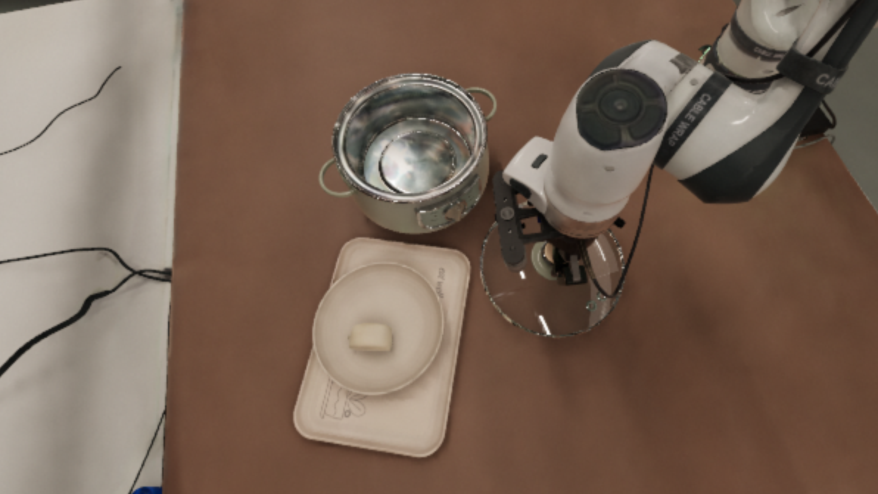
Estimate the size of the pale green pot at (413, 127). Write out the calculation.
Real size ≈ 25.8 cm
Edges: (333, 129), (488, 174)
Size in pixels = √((488 − 333)² + (174 − 129)²) = 161 px
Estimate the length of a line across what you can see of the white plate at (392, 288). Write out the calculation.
Real size ≈ 19.8 cm
Edges: (377, 262), (377, 394)
Size in pixels = 394 − 262 = 132 px
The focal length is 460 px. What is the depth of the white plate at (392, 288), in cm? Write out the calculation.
Distance from the camera = focal length × real size ÷ size in pixels = 460 × 19.8 ÷ 132 = 69.0 cm
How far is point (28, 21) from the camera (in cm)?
106.1
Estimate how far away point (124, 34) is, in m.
1.037
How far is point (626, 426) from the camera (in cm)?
65.3
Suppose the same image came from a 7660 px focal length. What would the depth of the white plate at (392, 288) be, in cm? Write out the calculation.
Distance from the camera = focal length × real size ÷ size in pixels = 7660 × 19.8 ÷ 132 = 1149.0 cm
